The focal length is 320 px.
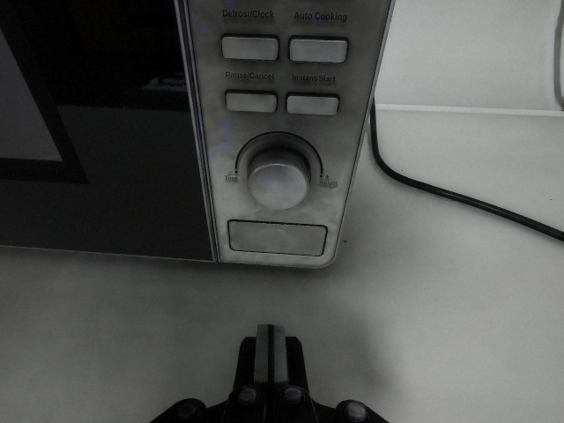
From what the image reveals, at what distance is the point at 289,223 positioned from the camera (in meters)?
0.190

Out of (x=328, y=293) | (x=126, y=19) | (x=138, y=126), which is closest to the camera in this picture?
(x=126, y=19)

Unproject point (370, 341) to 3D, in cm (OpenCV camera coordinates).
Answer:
(5.2, 7.6, 18.9)

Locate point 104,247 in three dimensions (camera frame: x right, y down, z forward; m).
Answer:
(-0.120, 0.024, 0.209)

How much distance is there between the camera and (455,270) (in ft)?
0.764

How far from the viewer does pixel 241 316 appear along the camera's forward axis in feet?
0.644

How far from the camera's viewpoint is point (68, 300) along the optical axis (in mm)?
198

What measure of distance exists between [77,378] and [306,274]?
0.146m

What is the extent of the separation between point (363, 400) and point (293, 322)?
0.055m

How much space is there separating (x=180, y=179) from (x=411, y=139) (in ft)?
1.011

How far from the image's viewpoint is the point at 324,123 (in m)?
0.148

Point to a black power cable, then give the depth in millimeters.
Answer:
(552, 231), 260 millimeters

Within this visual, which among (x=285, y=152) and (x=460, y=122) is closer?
(x=285, y=152)

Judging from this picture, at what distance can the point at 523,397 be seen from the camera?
0.170m

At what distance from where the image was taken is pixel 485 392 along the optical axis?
17.1 centimetres

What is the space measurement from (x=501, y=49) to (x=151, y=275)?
0.477 meters

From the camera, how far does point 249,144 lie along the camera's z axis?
0.156 metres

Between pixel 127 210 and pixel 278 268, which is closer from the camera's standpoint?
pixel 127 210
